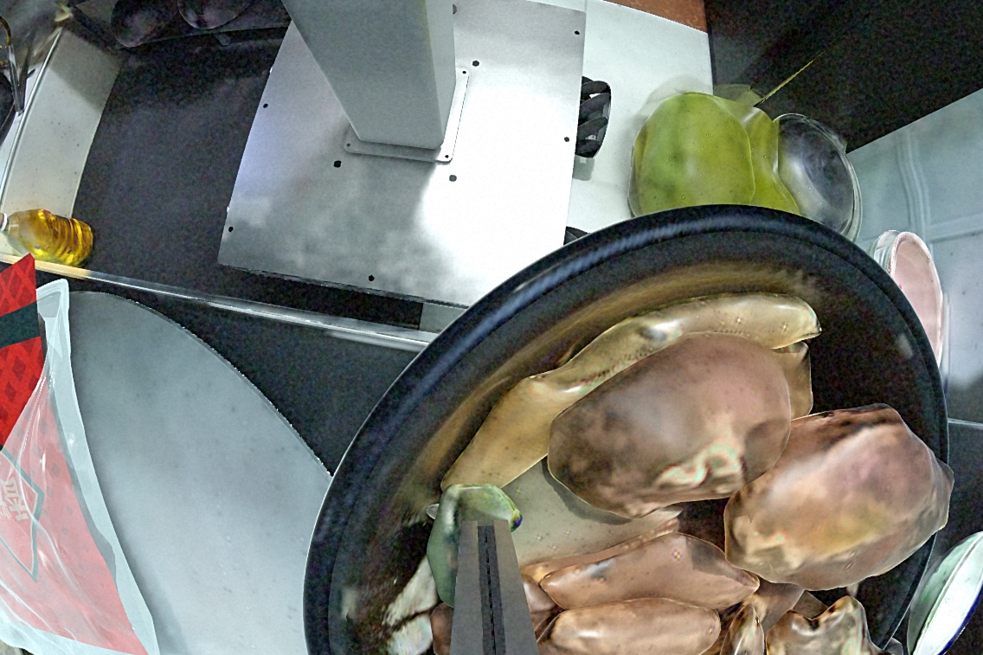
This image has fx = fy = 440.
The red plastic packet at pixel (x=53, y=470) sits 18.6 cm from the gripper's fingertips.
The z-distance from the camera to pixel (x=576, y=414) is 11.8 cm.
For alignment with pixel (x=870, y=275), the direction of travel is right.
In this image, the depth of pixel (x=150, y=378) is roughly 17.4 cm.
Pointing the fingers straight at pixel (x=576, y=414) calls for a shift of 2.5 cm right and 4.0 cm up.
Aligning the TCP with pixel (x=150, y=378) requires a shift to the left.
